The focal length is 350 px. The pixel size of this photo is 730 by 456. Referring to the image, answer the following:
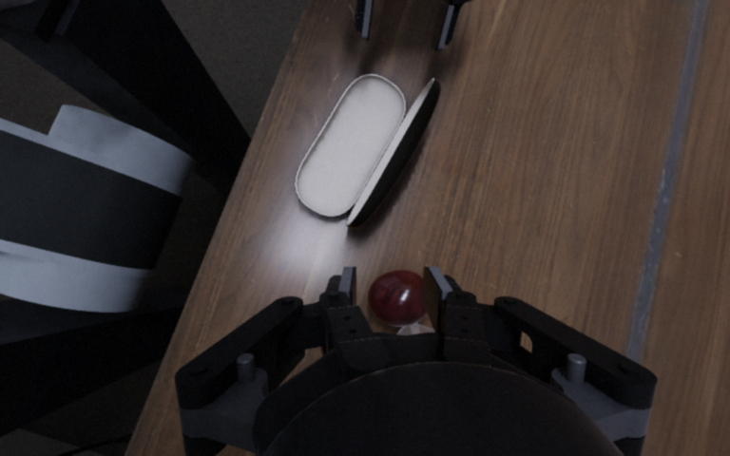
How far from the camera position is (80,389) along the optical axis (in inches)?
24.05

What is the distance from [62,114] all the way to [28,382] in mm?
398

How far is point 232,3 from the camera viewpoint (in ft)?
4.36

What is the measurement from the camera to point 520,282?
0.38 metres

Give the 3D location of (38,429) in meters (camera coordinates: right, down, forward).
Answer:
(-1.025, 0.634, 1.099)

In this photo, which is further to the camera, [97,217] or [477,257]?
[97,217]

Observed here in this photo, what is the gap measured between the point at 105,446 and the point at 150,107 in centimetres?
114.4

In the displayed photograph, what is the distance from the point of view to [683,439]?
1.227 ft

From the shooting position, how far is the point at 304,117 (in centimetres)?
38.7

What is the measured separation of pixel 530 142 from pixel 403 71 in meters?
0.17

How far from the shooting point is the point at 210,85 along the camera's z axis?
71.2 cm

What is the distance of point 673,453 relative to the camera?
37.1 centimetres

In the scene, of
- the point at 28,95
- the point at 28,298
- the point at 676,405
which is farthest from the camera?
the point at 28,95

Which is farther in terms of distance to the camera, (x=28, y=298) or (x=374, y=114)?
(x=28, y=298)

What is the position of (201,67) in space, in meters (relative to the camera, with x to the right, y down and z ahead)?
(-0.308, -0.302, 0.661)

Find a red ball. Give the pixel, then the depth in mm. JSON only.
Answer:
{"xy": [403, 286], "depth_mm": 324}

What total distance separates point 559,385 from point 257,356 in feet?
0.31

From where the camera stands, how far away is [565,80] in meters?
0.42

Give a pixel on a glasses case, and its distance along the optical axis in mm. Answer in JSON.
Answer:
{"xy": [339, 171], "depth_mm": 378}
